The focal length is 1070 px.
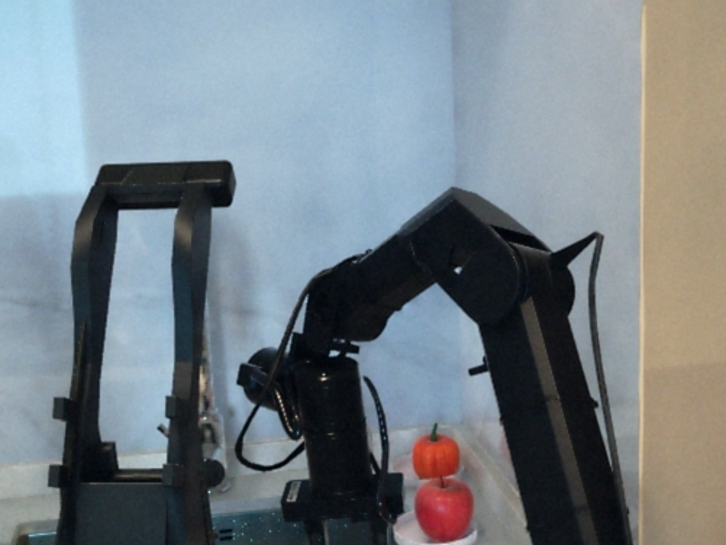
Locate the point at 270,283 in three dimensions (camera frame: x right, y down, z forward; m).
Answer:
(-0.127, 0.015, 1.474)

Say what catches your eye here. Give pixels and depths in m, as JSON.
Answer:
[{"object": "orange pumpkin", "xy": [436, 448], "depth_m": 1.434}, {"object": "red apple", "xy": [448, 508], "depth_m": 1.245}]

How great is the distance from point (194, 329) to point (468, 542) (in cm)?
61.9

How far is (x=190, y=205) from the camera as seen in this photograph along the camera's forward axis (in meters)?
0.780

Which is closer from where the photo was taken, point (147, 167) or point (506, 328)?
point (506, 328)

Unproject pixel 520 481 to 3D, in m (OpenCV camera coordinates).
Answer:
(0.109, 0.144, 0.741)

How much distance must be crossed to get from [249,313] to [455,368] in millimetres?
307

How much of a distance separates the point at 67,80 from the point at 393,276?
2.275 ft

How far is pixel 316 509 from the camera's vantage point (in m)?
0.948

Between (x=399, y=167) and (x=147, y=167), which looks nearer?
(x=147, y=167)

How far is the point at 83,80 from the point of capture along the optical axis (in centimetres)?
138.3

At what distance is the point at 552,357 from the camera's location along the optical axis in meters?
0.752

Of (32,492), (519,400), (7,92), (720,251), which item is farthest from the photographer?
(32,492)

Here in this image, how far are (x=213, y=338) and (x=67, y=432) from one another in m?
0.729

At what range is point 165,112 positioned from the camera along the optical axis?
4.618 feet

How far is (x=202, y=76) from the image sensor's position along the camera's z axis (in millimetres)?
1406

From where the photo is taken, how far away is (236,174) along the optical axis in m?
1.438

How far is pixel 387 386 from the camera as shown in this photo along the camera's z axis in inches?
60.25
